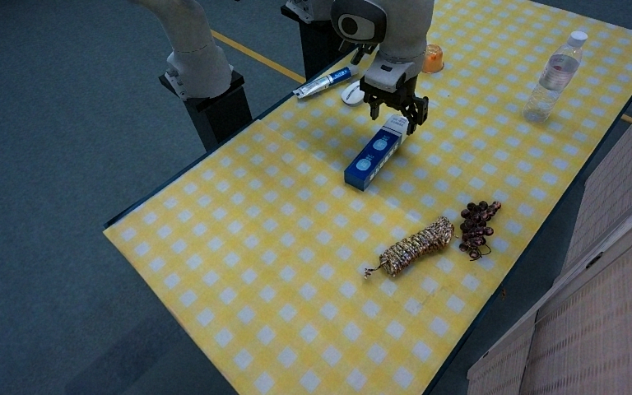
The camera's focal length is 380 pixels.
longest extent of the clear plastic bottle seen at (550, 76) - 198mm
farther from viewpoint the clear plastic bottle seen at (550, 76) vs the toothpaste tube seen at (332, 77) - the toothpaste tube
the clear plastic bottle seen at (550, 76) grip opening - 62mm
